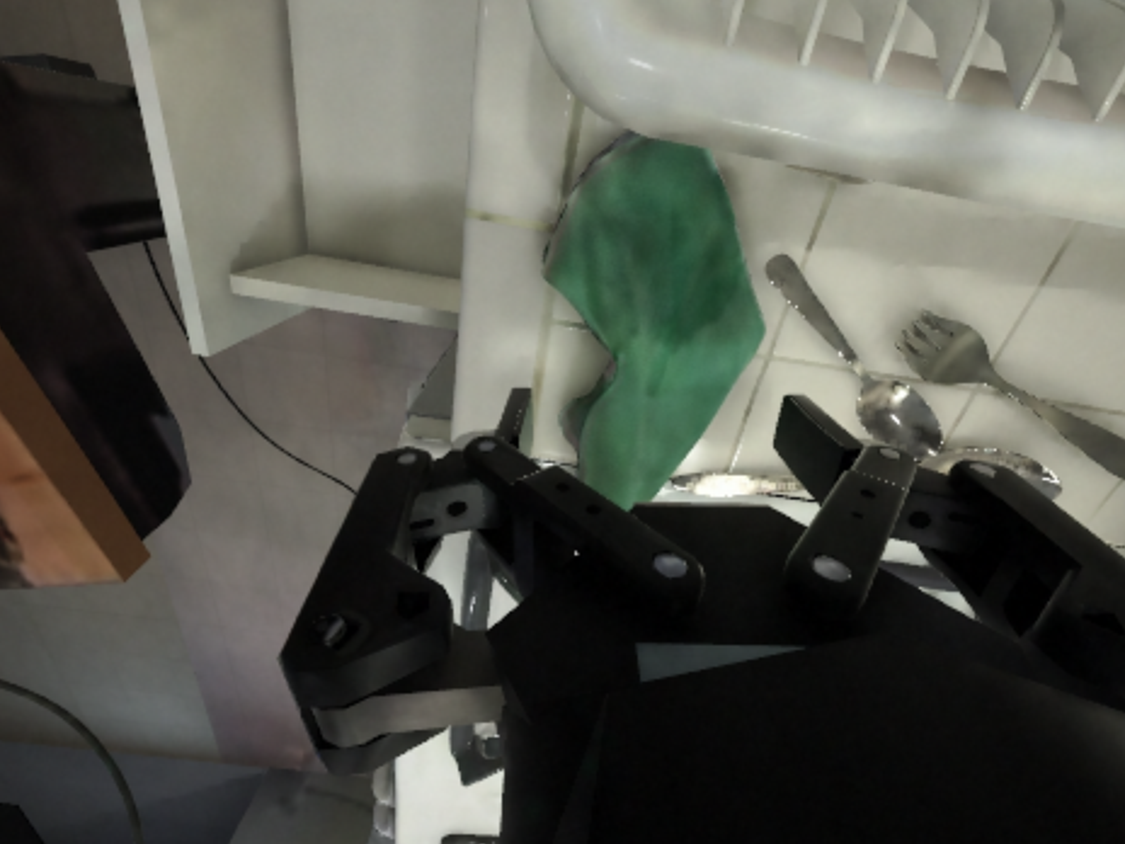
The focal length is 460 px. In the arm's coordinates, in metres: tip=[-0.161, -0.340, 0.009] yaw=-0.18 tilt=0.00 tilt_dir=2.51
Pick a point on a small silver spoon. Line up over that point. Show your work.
Small silver spoon: pixel (878, 403)
Going straight down, the gripper lands at: (642, 382)
Gap right in the picture ≈ 0.131 m
Gap up in the picture ≈ -0.028 m
Picture right, in the arm's axes = (cos(yaw), sin(yaw)) = (cos(-0.18), sin(-0.18)) = (0.984, -0.179)
Picture up, in the arm's axes = (-sin(yaw), cos(yaw)) = (0.179, 0.984)
Move = gap right × picture right + gap up × picture up = 0.131 × (0.984, -0.179) + (-0.028) × (0.179, 0.984) = (0.124, -0.051) m
Goal = tip + move = (-0.161, -0.340) + (0.124, -0.051) = (-0.037, -0.391) m
Length of the move = √(0.124² + (-0.051)²) = 0.134 m
Lined up before moving (within 0.02 m)? 0.134 ≥ 0.02, so no
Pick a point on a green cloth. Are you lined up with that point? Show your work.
Green cloth: pixel (660, 309)
Going straight down, the gripper lands at: (642, 382)
Gap right in the picture ≈ 0.006 m
Gap up in the picture ≈ 0.027 m
Picture right, in the arm's axes = (cos(yaw), sin(yaw)) = (cos(-0.18), sin(-0.18)) = (0.984, -0.179)
Picture up, in the arm's axes = (-sin(yaw), cos(yaw)) = (0.179, 0.984)
Move = gap right × picture right + gap up × picture up = 0.006 × (0.984, -0.179) + 0.027 × (0.179, 0.984) = (0.011, 0.025) m
Goal = tip + move = (-0.161, -0.340) + (0.011, 0.025) = (-0.150, -0.315) m
Length of the move = √(0.011² + 0.025²) = 0.027 m
Lined up (within 0.02 m)? 0.027 ≥ 0.02, so no
